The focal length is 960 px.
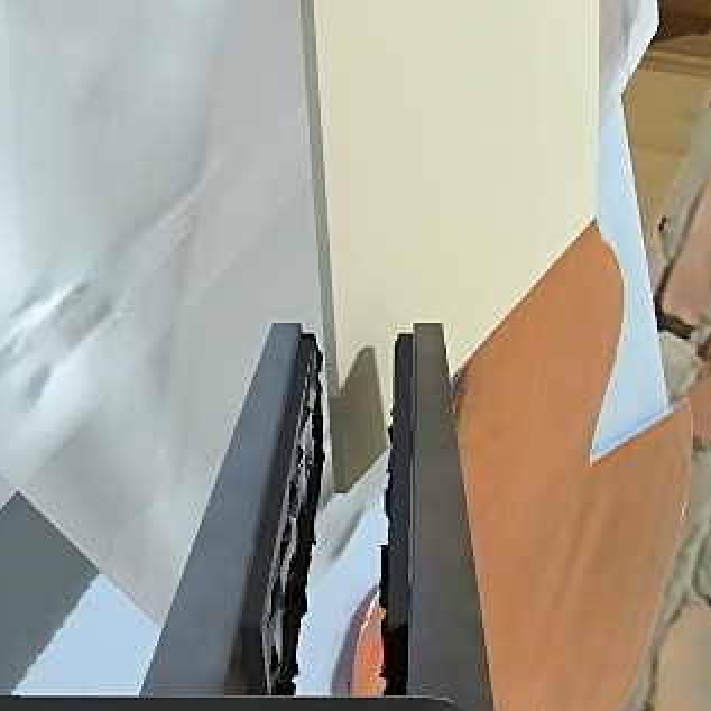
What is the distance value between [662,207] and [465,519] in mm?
920

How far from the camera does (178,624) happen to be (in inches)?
3.56

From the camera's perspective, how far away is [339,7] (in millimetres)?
121

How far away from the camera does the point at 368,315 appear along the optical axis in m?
0.139

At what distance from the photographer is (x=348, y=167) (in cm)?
12.8

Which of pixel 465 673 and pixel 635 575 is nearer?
pixel 465 673

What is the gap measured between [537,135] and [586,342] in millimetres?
188

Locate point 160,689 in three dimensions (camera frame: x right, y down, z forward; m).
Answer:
(-0.016, 0.028, 0.085)

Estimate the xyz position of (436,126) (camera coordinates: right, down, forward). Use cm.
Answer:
(1.3, -3.8, 15.8)

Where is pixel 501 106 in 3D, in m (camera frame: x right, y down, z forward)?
(0.030, -0.051, 0.193)

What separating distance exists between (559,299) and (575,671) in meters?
0.266

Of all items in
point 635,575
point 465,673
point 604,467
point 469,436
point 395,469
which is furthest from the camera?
point 635,575

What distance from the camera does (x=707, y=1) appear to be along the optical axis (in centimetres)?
95.1

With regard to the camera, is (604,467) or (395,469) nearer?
(395,469)

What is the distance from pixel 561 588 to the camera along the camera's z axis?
1.526 ft

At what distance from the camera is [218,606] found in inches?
3.62

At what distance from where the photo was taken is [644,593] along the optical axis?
2.082ft

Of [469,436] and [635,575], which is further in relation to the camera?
[635,575]

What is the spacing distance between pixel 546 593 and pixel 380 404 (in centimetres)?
32.6

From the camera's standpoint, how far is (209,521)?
10.1cm

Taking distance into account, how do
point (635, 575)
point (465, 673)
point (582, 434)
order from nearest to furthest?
point (465, 673)
point (582, 434)
point (635, 575)

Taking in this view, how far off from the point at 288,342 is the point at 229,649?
50mm

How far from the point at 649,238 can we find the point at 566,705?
538 millimetres
